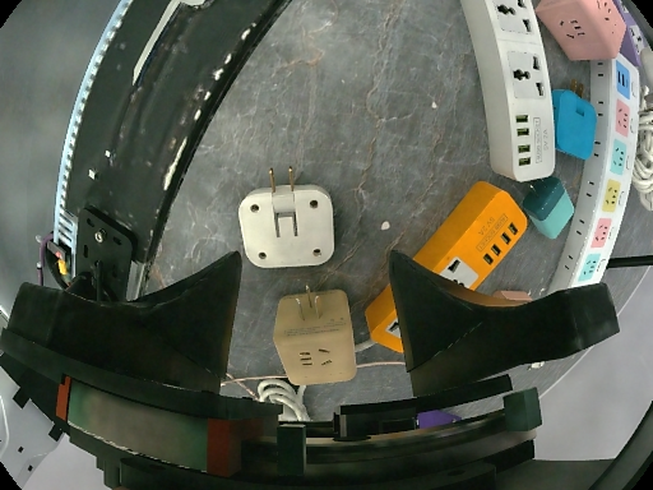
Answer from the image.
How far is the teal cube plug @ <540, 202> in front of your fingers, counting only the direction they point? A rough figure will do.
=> 4 centimeters
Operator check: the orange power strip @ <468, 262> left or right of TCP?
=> Right
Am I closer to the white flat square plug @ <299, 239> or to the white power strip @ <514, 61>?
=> The white flat square plug
